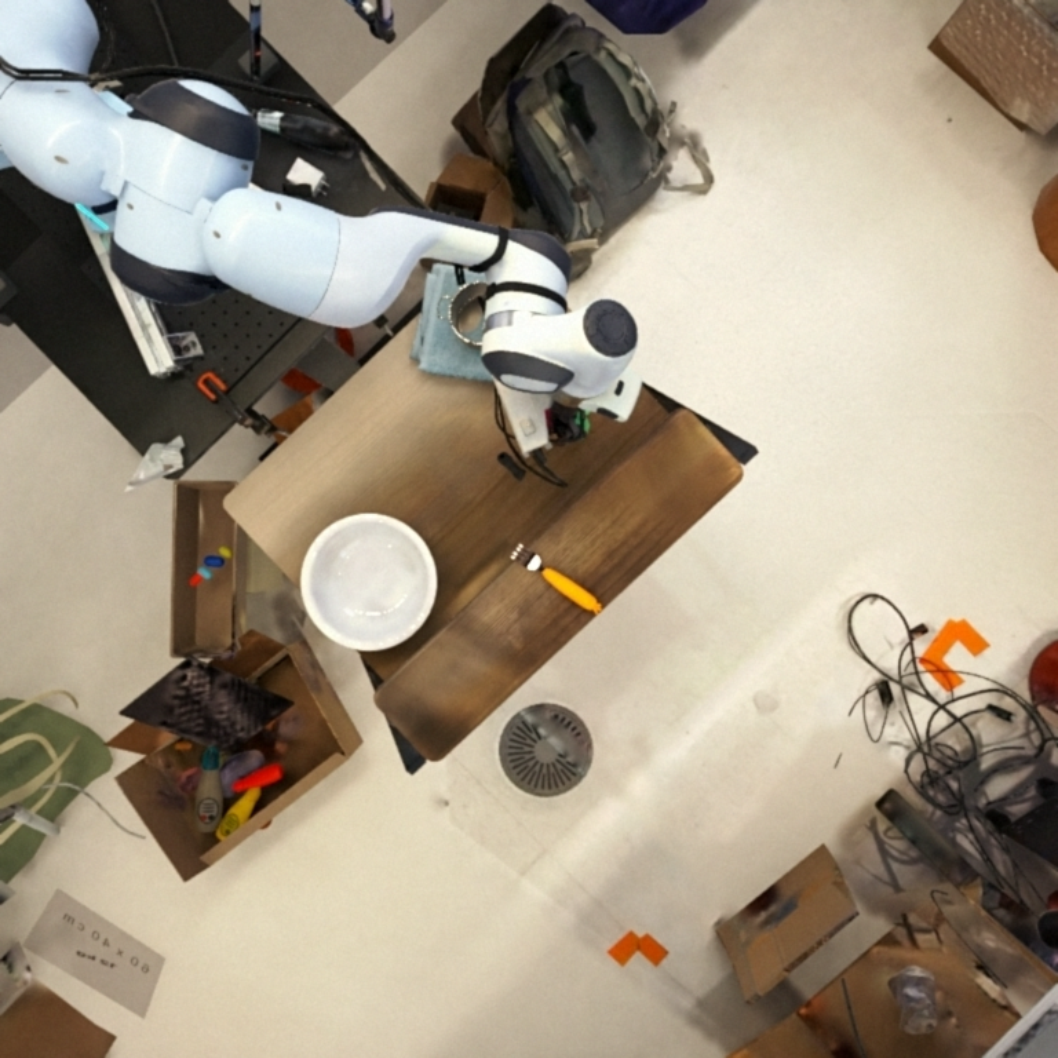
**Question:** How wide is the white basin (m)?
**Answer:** Probably around 0.21 meters.

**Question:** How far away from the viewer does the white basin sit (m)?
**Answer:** 1.38 meters, roughly.

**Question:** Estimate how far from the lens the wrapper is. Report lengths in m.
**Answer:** 1.34 meters, roughly.

